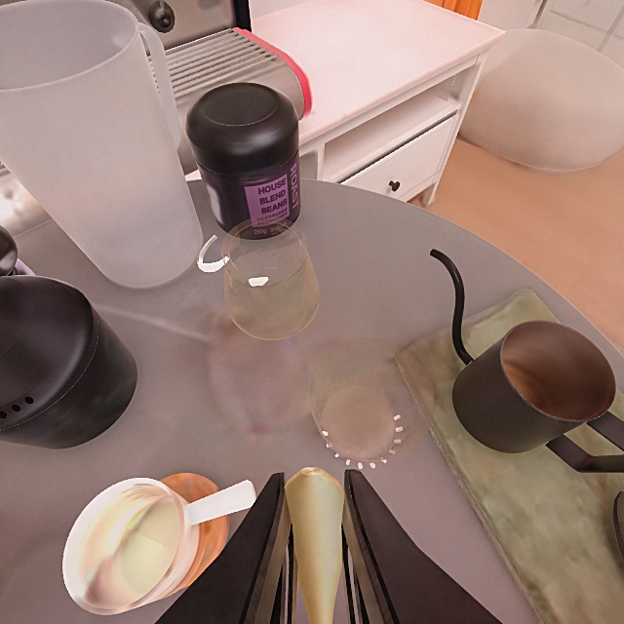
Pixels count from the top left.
Q1. Please compare the gold spoon near x=315, y=503 and the espresso machine near x=156, y=15 and say which is nearer to the camera. Tell me briefly.
A1. Should be the gold spoon.

Q2. Which is the more distant of the clear glass tumbler near x=381, y=399 and the white orange container near x=110, y=539? Answer in a sentence.
A2. The farther one is the clear glass tumbler.

Q3. how far away is point x=84, y=189 from the clear glass tumbler near x=381, y=399
Tell me briefly.
A3. Straight line: 28.8 centimeters.

Q4. Say the depth of point x=474, y=615. Tell me briefly.
A4. Maybe 4.4 centimeters.

Q5. What's the z-distance of point x=29, y=120 from the camera? Answer in a sentence.
A5. Its depth is about 21.2 centimeters.

